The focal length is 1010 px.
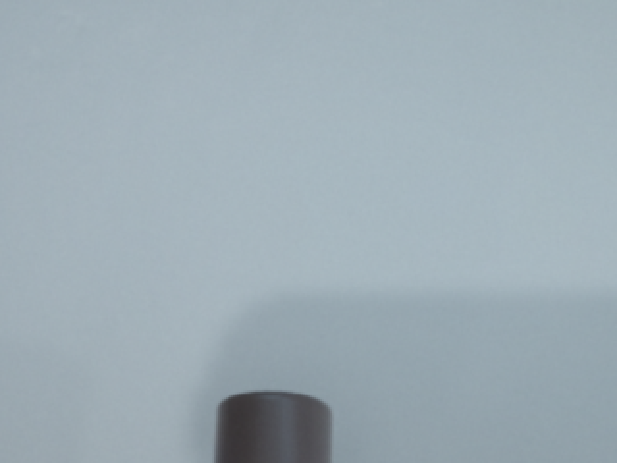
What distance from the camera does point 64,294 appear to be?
0.532ft

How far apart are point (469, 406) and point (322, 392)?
0.074ft

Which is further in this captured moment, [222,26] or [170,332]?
[222,26]

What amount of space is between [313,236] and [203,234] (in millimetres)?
18

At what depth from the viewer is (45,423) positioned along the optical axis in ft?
0.507

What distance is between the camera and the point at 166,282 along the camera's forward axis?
6.39 inches

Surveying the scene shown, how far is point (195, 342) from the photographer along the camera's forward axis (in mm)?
158

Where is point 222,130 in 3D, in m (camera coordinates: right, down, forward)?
(-0.014, -0.017, 0.172)

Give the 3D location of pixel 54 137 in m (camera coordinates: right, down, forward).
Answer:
(-0.042, -0.016, 0.173)

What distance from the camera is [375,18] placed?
0.588ft

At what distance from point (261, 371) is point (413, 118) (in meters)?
0.050

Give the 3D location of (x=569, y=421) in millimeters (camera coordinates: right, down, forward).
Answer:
(40, 29, 151)

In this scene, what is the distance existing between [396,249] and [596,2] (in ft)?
0.196

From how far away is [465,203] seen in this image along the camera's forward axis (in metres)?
0.165

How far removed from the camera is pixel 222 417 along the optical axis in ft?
0.327

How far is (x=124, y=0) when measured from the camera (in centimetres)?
18.3

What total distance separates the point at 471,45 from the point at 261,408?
0.326ft

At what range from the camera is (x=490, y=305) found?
0.158m

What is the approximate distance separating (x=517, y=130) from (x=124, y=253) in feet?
0.225
